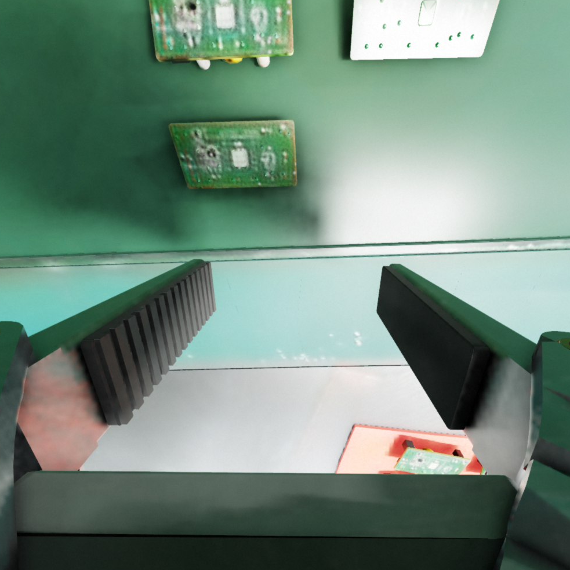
(1) How much distance separates the camera from pixel (x=541, y=100)? (in cm) Leave out the unit.
Solution: 13.0
(2) How much distance separates the camera from pixel (x=270, y=180)? (in cm) Leave out the unit.
Solution: 14.5
(3) How much distance separates the camera from pixel (x=133, y=218)? (in cm) Leave out the unit.
Solution: 17.1
(4) How much distance separates the camera from pixel (x=419, y=90)? (in cm) Leave out the unit.
Solution: 13.5
(5) How much distance separates the camera from pixel (x=250, y=25)? (in cm) Leave out the unit.
Solution: 12.2
(6) How much distance separates the camera from pixel (x=231, y=274)? (in cm) Leave out the unit.
Solution: 17.3
(7) Distance of pixel (x=523, y=282) from the lens? (in cm) Leave out the unit.
Solution: 15.7
